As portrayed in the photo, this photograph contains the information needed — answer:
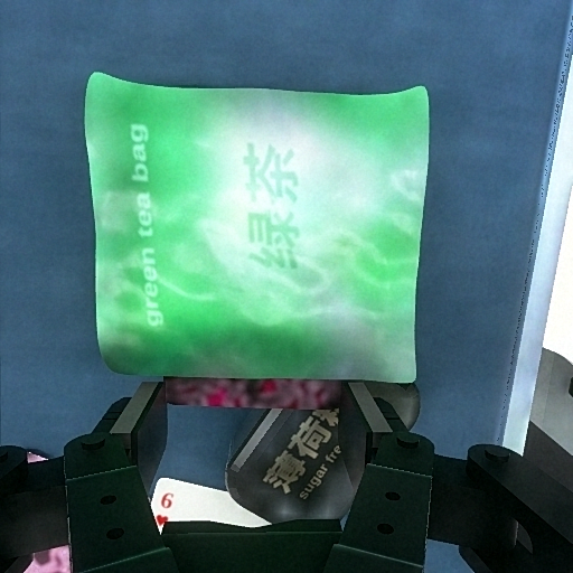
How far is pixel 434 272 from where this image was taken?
189 millimetres

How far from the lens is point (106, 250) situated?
0.138m

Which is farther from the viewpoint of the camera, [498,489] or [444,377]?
[444,377]

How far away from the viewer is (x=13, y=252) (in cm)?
17.9

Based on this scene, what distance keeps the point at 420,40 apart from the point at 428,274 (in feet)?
0.279

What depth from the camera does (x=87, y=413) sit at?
0.631ft

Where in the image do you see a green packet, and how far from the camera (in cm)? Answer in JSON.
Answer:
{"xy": [318, 288], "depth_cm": 14.3}

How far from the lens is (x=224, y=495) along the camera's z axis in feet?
0.661

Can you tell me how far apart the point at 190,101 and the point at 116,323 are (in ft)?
0.219

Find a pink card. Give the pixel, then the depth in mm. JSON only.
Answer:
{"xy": [178, 395], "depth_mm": 150}

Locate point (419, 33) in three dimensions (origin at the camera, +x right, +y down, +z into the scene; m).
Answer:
(0.047, -0.090, 0.172)

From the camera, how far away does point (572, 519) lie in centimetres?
8.5

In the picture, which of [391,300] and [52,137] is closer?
[391,300]

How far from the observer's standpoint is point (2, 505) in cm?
9.6

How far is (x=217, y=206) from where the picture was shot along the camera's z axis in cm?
13.6

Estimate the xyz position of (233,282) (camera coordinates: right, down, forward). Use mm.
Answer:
(-16, -1, 141)

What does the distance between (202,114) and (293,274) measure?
0.051m

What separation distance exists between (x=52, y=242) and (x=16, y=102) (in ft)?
0.163

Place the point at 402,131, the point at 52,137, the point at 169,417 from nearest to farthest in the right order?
the point at 402,131 < the point at 52,137 < the point at 169,417
